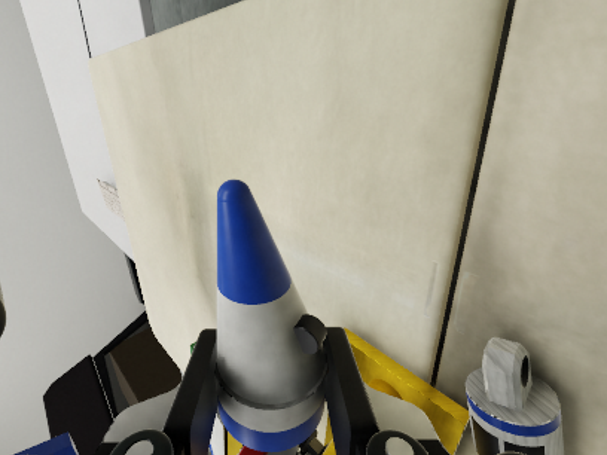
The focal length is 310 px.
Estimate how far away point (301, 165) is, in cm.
23.3
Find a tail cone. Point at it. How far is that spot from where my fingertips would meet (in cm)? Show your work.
Where the fingertips would meet: at (272, 352), depth ≈ 10.5 cm
Tail cone: at (290, 394), depth ≈ 8.4 cm
Ahead = object depth - fingertip depth = 8.4 - 10.5 = -2.1 cm
Right of the fingertips ≈ 0.5 cm
Down from the fingertips ≈ 0.2 cm
Straight-line distance = √(ahead² + right² + down²) = √((-2.1)² + 0.5² + 0.2²) = 2.2 cm
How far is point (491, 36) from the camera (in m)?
0.13
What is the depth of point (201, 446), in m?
0.08
